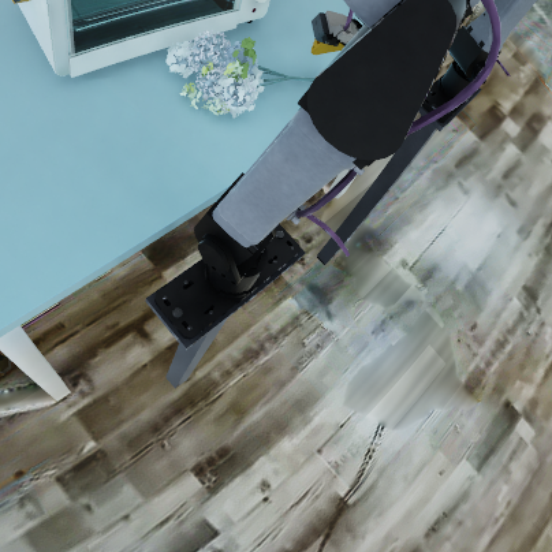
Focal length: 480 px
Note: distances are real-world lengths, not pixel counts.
- How far from pixel <319, 140> is pixel <205, 86>? Reply in plain English.
- Just about 0.446 meters.
- If you stretched a string from pixel <487, 71> straight to pixel <517, 0>, how long would it be? Reply in plain English.
- Close to 0.583 meters.
- I want to know how far pixel <517, 0> is from the camera. Reply in plain English.
- Estimated at 0.650 meters.
